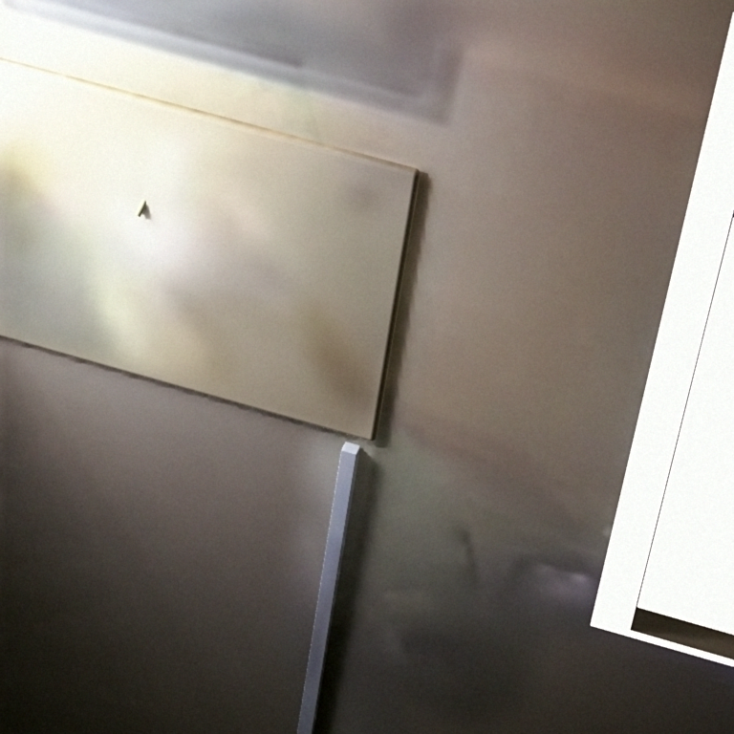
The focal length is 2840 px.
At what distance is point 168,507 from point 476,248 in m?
0.63

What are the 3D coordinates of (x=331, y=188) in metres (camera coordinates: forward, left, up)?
(3.450, 0.044, 0.217)

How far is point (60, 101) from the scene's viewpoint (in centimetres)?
349.3

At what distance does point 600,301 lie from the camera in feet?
11.29

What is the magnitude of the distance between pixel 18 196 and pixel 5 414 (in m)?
0.35

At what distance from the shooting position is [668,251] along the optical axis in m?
3.38

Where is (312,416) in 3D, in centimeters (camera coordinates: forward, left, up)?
(364.2, 7.1, -6.3)

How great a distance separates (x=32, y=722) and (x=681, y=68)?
1467 millimetres

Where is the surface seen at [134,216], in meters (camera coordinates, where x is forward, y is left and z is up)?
(3.553, 0.292, 0.189)

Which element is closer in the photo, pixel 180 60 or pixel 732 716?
pixel 180 60

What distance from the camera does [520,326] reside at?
3.49 metres

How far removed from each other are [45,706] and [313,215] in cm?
97.7

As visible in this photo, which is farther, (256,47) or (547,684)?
(547,684)

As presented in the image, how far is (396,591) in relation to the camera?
3.77m

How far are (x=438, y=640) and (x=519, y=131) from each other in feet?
2.59

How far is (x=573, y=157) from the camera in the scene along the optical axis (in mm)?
3346

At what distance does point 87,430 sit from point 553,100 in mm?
846

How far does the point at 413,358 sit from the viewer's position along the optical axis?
3.56m

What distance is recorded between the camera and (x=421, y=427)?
11.867 ft

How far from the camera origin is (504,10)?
10.726 ft

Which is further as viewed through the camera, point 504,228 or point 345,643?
point 345,643
